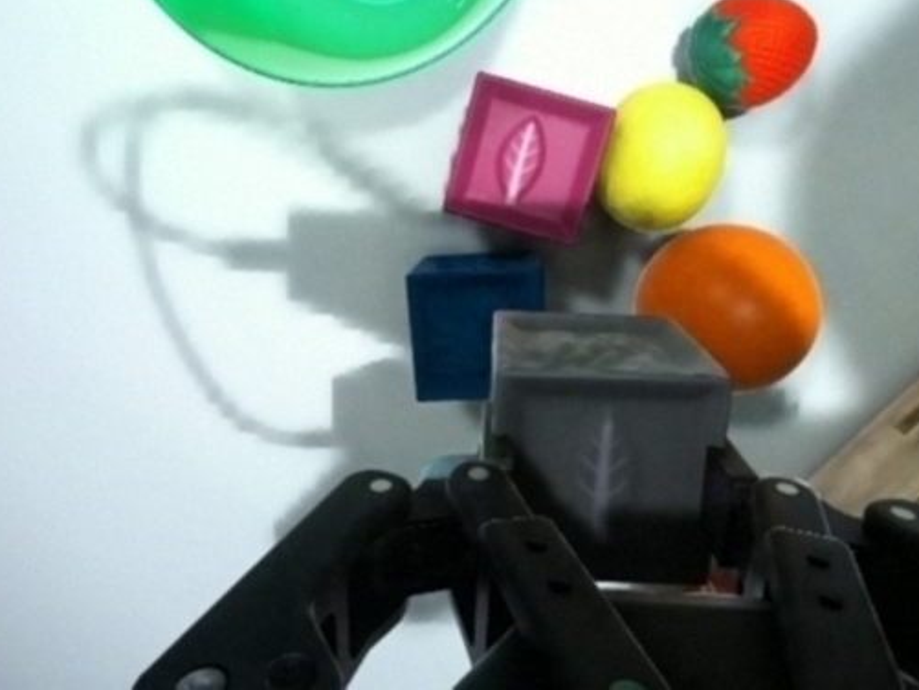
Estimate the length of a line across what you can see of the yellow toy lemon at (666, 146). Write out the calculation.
Physical size ≈ 5.8 cm
Endpoints: (644, 230), (683, 84)
Apparent size = √((683 - 644)² + (230 - 84)²) = 151 px
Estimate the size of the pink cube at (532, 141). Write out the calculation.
Physical size ≈ 5.3 cm
Endpoints: (508, 229), (547, 90)
Apparent size = √((547 - 508)² + (229 - 90)²) = 144 px
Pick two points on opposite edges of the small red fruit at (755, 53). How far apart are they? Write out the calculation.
Physical size ≈ 4.6 cm
Endpoints: (709, 7), (790, 88)
Apparent size = √((790 - 709)² + (88 - 7)²) = 115 px
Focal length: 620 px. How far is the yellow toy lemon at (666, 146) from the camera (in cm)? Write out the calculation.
Depth = focal length · physical size / apparent size = 620 · 5.8 / 151 = 23.8 cm
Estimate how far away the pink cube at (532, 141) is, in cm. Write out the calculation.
Depth = focal length · physical size / apparent size = 620 · 5.3 / 144 = 22.8 cm
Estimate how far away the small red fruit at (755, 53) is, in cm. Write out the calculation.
Depth = focal length · physical size / apparent size = 620 · 4.6 / 115 = 24.8 cm
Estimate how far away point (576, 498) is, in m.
0.149
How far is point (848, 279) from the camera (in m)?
0.291
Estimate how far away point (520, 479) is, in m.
0.149
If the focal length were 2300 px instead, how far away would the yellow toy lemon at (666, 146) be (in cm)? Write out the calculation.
Depth = focal length · physical size / apparent size = 2300 · 5.8 / 151 = 88.3 cm
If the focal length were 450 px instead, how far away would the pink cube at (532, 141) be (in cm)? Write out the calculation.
Depth = focal length · physical size / apparent size = 450 · 5.3 / 144 = 16.6 cm
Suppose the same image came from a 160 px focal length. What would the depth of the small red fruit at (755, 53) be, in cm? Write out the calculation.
Depth = focal length · physical size / apparent size = 160 · 4.6 / 115 = 6.4 cm
